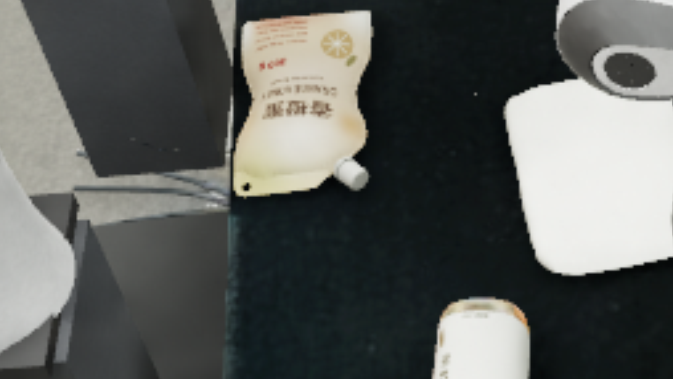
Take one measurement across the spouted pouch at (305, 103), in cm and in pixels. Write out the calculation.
True size: about 9.0 cm
Opposite edges: (251, 100), (357, 106)
Apparent size = sqrt((357 - 251)^2 + (106 - 100)^2) = 106 px
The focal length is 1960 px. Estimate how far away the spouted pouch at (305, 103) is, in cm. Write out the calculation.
Distance = focal length * true size / apparent size = 1960 * 9.0 / 106 = 166.4 cm
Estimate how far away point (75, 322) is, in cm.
153.0
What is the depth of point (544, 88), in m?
1.583
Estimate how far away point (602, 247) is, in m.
1.478
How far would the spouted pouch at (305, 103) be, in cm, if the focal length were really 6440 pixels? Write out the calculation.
Distance = focal length * true size / apparent size = 6440 * 9.0 / 106 = 546.8 cm
